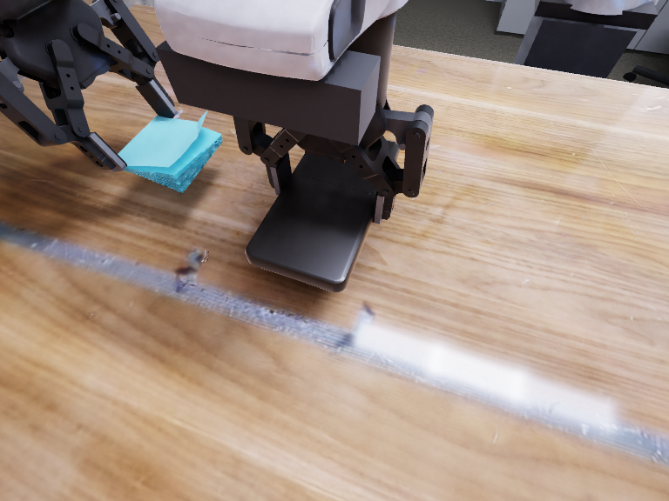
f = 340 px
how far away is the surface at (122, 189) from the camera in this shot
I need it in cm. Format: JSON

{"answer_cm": 37.3}

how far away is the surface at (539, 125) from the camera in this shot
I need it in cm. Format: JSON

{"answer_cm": 41.7}

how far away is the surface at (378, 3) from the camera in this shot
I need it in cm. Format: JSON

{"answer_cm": 14.0}

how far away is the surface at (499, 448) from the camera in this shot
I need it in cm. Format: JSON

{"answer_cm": 23.3}

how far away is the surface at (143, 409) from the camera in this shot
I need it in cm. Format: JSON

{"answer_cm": 25.1}

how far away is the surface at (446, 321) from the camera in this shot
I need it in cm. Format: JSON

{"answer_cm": 28.3}

